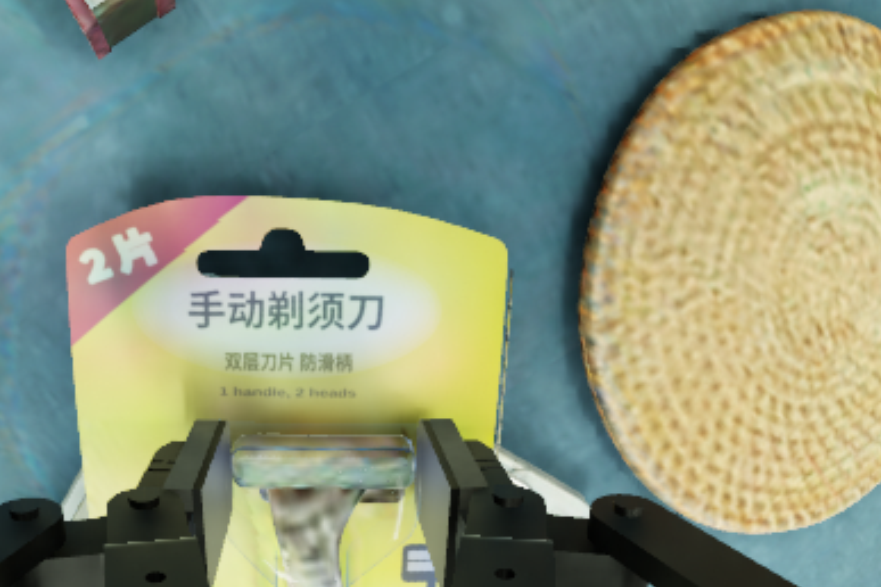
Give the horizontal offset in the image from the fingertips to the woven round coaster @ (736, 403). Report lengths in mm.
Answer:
118 millimetres to the right
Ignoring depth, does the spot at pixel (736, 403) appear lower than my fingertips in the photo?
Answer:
no
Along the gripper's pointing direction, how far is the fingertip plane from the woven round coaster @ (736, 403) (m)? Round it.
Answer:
approximately 0.03 metres
